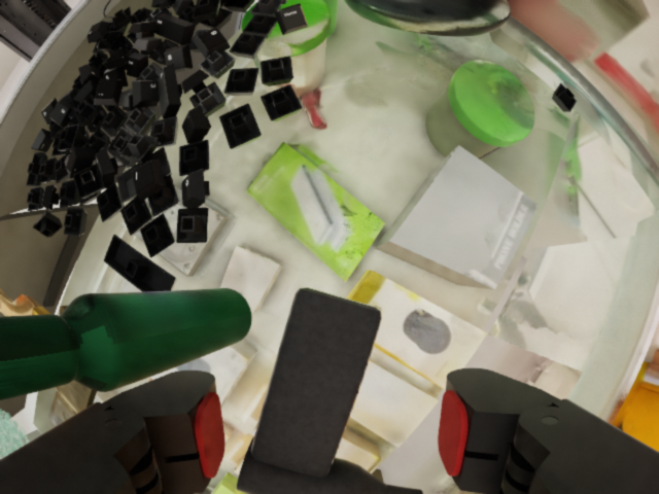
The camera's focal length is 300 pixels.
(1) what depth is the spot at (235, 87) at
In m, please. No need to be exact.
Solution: 0.15
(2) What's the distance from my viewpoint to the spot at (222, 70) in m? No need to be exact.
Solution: 0.15
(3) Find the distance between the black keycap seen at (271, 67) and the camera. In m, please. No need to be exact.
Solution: 0.15
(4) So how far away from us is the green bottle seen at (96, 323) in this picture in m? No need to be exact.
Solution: 0.06
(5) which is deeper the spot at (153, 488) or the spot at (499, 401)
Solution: spot at (499, 401)
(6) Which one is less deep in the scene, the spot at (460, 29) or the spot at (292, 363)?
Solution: spot at (292, 363)
